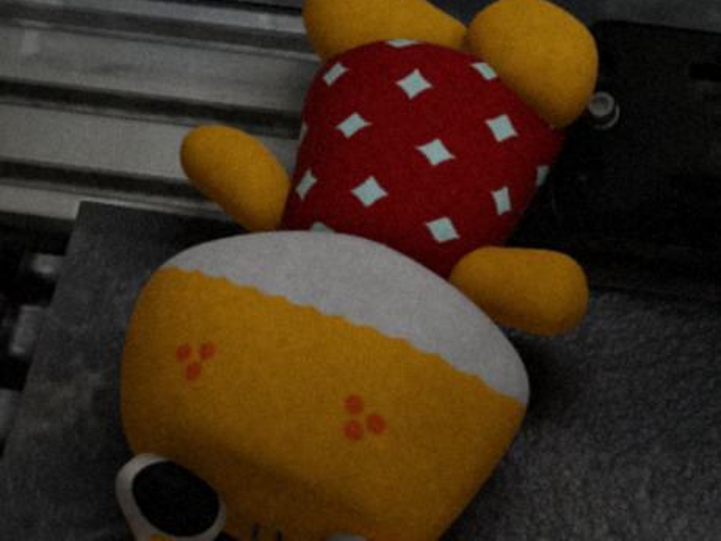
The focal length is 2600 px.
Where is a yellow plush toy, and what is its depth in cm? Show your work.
Position in the image: (306, 323)
Endpoints: (189, 249), (579, 267)
Apparent span = sqrt((579 - 189)**2 + (267 - 249)**2) = 390 px
Actual span ~ 11.5 cm
Distance from the camera = focal length * actual span / apparent span = 2600 * 11.5 / 390 = 76.7 cm
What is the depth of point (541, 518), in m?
0.783
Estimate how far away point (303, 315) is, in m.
0.733
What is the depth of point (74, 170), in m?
0.855
